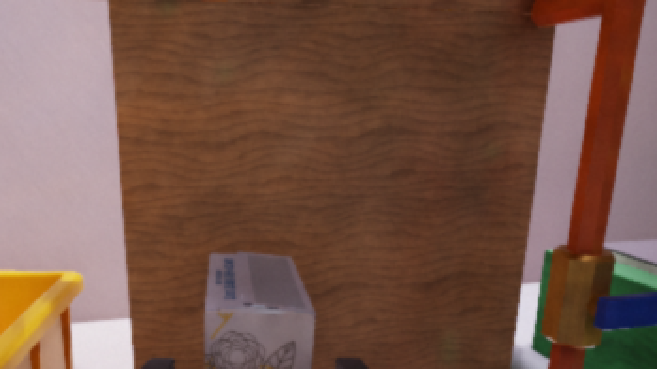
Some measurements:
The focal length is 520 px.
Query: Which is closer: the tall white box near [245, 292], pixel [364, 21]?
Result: the tall white box near [245, 292]
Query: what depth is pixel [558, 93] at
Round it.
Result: 0.52 m
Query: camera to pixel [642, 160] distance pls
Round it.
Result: 0.56 m
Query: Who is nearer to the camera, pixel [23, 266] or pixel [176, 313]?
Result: pixel [176, 313]
